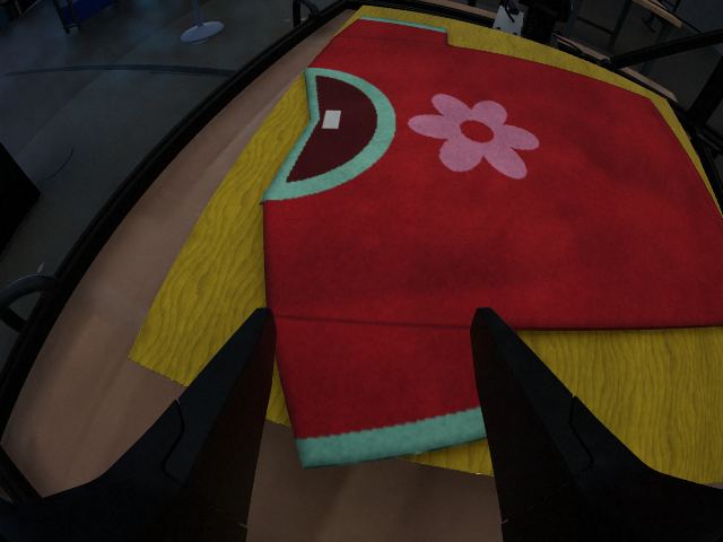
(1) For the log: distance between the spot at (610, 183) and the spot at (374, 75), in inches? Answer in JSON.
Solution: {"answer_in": 8.6}
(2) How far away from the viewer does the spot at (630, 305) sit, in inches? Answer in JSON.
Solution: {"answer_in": 7.0}
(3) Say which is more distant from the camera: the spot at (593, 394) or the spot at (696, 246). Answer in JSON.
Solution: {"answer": "spot at (696, 246)"}
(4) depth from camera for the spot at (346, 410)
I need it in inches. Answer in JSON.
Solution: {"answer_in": 6.0}
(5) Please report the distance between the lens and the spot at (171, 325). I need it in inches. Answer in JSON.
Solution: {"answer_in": 6.8}
